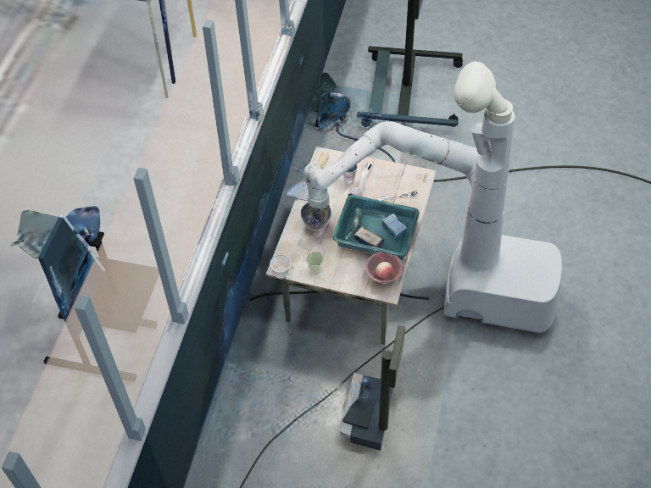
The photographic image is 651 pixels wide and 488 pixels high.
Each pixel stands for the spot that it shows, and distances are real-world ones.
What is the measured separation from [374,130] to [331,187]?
1.796 ft

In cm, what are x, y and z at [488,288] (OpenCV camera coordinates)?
(74.3, 20.3, 442.8)

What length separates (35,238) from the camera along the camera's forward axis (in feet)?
14.439

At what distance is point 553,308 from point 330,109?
1730 mm

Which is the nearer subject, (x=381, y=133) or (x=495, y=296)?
(x=381, y=133)

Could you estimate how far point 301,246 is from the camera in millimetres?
4390

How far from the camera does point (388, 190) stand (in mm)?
4580

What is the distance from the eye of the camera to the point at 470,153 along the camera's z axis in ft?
13.560

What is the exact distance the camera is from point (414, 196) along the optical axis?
4.552m

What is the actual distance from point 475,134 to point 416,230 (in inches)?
28.60

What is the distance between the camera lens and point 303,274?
14.100 feet

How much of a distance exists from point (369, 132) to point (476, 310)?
102.3 centimetres

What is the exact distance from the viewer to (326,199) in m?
4.183

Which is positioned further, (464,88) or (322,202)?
(322,202)

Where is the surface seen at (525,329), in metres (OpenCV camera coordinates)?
(0.937, 0.398, 4.544)

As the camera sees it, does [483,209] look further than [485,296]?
No

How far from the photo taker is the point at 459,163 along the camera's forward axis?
4.119 meters

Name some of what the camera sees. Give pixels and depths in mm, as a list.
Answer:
- white cup [277, 264]: 4325 mm
- blue grey sponge [398, 230]: 4383 mm
- green tray [373, 219]: 4469 mm
- blue bag [328, 106]: 5420 mm
